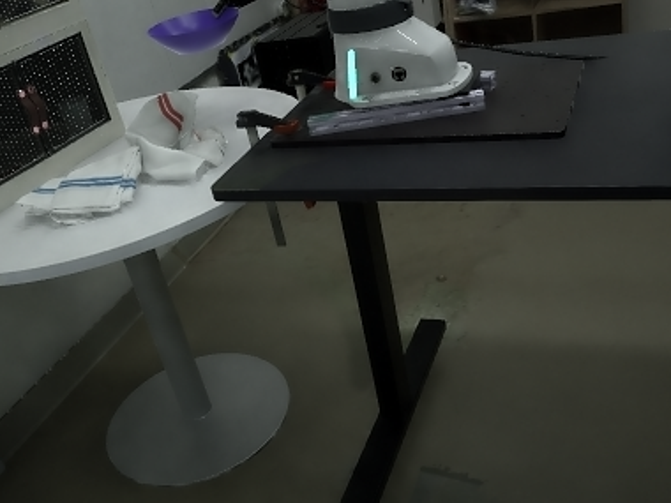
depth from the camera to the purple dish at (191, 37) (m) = 1.47
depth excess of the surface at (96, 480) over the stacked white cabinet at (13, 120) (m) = 0.34
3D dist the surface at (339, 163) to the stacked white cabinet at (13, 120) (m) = 0.75
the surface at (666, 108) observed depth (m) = 1.02
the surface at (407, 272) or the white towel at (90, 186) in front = white towel at (90, 186)
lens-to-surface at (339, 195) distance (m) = 1.00
